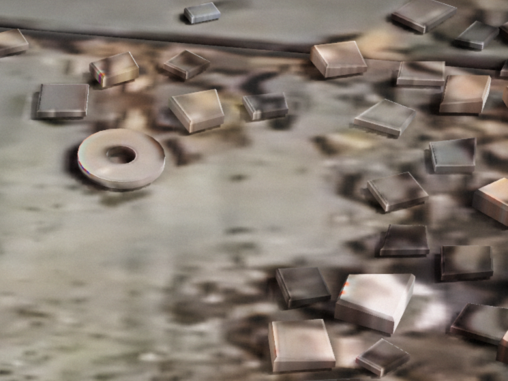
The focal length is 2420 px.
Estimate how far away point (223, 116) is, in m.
0.508
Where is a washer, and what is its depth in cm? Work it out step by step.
Location: (140, 146)
Edges: (77, 158), (165, 158)
Apparent size = 165 − 77 = 88 px
Actual size ≈ 1.8 cm
Distance from the camera = focal length × actual size ÷ apparent size = 2420 × 1.8 ÷ 88 = 49.5 cm
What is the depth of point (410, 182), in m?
0.492
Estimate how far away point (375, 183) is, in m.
0.491
